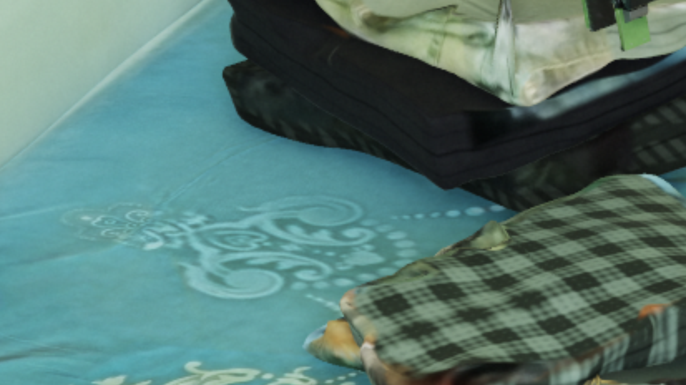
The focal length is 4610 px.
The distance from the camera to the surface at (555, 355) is 11.2 ft.
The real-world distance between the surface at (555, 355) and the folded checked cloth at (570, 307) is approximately 0.2 ft.
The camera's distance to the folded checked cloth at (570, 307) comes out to 11.3 ft.
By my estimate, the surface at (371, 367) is 11.2 ft from the camera.
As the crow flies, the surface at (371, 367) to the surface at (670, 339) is 0.7 ft.
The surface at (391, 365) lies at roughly 11.2 ft from the camera.
